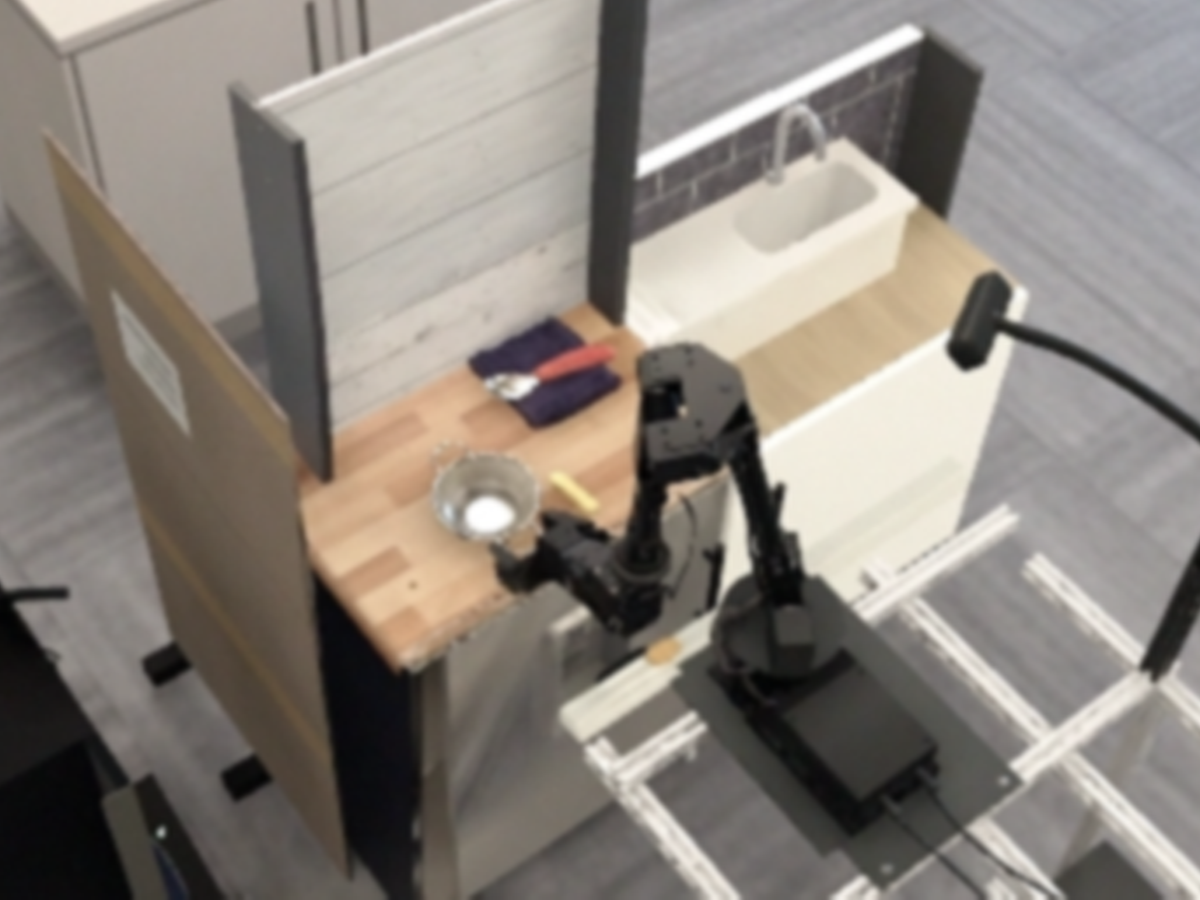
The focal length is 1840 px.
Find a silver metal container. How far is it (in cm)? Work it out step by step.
Position in the image: (498, 488)
Opposite edges: (434, 481), (534, 512)
Span in pixels = sqrt((534 - 434)^2 + (512 - 481)^2) = 105 px
True span ≈ 9.5 cm
Distance from the camera = focal length * true span / span in pixels = 1840 * 9.5 / 105 = 166.5 cm
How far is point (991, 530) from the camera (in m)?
1.677
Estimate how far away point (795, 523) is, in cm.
204.9
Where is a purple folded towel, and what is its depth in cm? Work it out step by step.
Position in the image: (547, 397)
Opposite edges: (523, 416), (613, 371)
Span in pixels = sqrt((613 - 523)^2 + (416 - 371)^2) = 101 px
True span ≈ 10.1 cm
Distance from the camera = focal length * true span / span in pixels = 1840 * 10.1 / 101 = 184.0 cm
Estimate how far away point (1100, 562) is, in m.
2.412
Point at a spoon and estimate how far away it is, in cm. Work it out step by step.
Position in the image: (575, 358)
Opposite edges: (490, 392), (615, 352)
Span in pixels = sqrt((615 - 490)^2 + (392 - 352)^2) = 131 px
True span ≈ 12.9 cm
Distance from the camera = focal length * true span / span in pixels = 1840 * 12.9 / 131 = 181.2 cm
